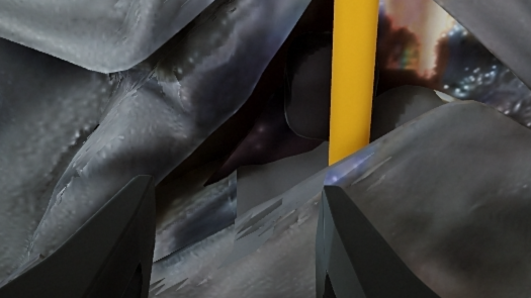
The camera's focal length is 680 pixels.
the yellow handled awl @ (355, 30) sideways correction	3 centimeters to the right.
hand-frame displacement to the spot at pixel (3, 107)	7 centimeters to the left, 3 centimeters down and 7 centimeters forward.
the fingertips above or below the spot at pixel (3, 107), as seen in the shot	Below.
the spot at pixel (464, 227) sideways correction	6 centimeters to the right.
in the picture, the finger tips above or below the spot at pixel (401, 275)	Above.
